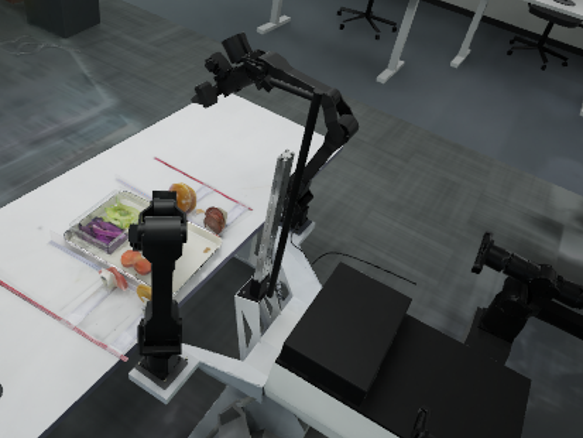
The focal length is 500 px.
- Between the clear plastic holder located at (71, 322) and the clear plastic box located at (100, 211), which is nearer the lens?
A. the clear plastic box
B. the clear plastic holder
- B. the clear plastic holder
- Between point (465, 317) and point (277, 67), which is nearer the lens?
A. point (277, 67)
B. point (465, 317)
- A. point (277, 67)
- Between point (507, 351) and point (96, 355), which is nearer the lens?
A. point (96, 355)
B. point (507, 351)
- A. point (96, 355)
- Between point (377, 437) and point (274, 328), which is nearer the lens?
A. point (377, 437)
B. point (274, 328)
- A. point (377, 437)
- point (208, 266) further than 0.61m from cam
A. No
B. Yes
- B. Yes
